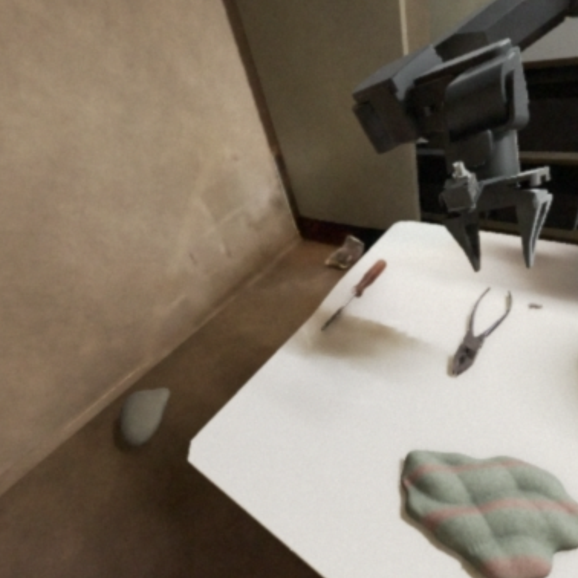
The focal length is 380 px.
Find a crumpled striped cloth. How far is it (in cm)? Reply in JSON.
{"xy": [506, 502], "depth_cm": 34.8}
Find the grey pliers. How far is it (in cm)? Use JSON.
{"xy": [468, 352], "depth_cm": 50.8}
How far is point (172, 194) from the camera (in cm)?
183.0
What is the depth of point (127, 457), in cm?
156.9
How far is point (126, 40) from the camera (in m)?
1.513
